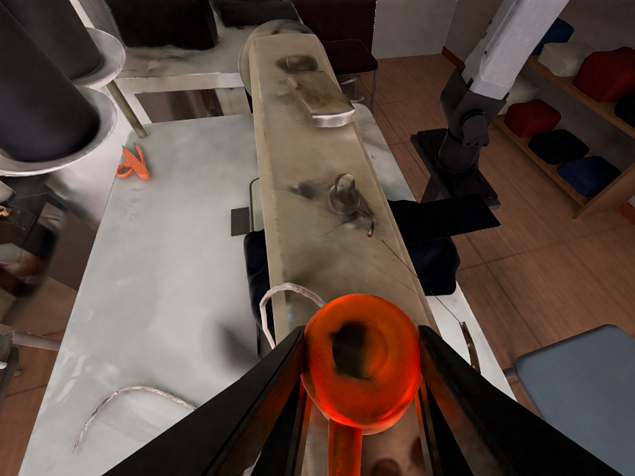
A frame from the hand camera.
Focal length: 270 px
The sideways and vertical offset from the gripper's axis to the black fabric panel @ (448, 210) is 11.8 cm to the right and 4.0 cm down.
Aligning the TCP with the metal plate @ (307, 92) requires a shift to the left.
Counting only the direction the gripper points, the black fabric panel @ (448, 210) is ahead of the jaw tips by 27.7 cm.
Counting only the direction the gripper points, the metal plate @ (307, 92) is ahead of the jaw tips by 16.5 cm.
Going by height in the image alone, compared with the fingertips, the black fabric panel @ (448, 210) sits higher.
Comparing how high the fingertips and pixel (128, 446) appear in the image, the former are higher.
